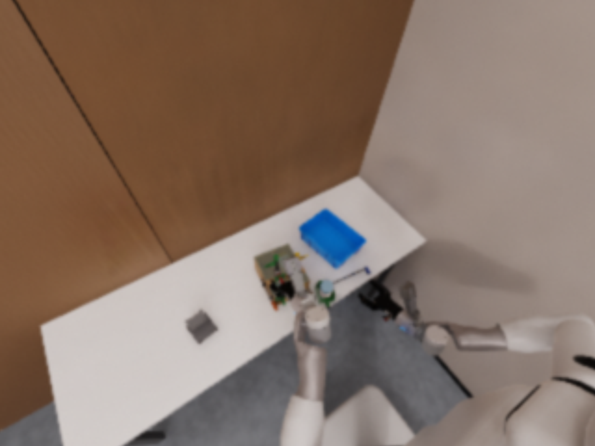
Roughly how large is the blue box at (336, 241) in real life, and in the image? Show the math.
Real span ~ 25.2 cm
Endpoints: (308, 220), (353, 255)
Span in pixels = sqrt((353 - 308)**2 + (255 - 220)**2) = 57 px
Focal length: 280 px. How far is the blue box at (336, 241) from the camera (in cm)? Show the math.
Depth = focal length * real span / span in pixels = 280 * 25.2 / 57 = 123.8 cm
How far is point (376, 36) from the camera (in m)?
0.894
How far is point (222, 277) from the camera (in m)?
1.101
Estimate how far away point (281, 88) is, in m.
0.833
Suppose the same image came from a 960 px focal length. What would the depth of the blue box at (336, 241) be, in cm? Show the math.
Depth = focal length * real span / span in pixels = 960 * 25.2 / 57 = 424.4 cm
